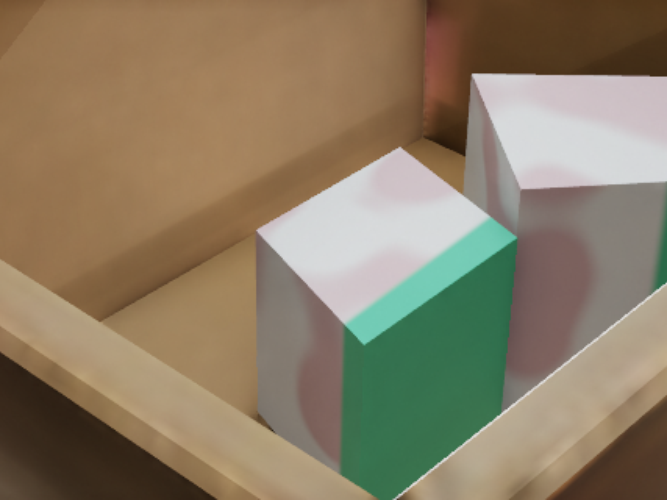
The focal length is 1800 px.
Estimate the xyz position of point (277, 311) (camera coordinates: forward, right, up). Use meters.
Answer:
(0.575, -0.018, -0.020)

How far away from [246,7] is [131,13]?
0.055m

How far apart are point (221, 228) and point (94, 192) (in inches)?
2.76

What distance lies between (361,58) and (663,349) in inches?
19.09

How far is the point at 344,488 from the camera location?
8.32 inches

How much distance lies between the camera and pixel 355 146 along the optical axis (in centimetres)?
72.6

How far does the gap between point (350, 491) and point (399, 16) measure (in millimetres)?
521

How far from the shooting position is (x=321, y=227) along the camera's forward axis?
57.2 cm

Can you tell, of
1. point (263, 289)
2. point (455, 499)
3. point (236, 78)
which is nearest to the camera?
point (455, 499)

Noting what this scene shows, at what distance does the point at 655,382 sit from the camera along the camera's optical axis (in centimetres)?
22.9

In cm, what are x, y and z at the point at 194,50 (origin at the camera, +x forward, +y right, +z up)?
(64.0, -4.9, 7.1)

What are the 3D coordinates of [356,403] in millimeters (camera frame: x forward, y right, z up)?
(542, 7, -46)

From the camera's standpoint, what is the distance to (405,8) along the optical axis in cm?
71.8

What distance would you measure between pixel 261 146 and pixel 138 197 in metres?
0.061

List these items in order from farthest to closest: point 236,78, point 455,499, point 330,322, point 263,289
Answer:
point 236,78, point 263,289, point 330,322, point 455,499

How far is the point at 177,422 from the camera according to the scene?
220 mm

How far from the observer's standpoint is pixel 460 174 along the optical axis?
2.413 feet

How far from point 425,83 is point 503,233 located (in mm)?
185

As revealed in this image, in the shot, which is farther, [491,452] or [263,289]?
[263,289]

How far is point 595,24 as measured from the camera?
67.1cm

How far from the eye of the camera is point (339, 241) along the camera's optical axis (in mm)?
566

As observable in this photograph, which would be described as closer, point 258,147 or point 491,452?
point 491,452

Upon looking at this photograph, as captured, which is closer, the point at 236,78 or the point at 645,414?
the point at 645,414
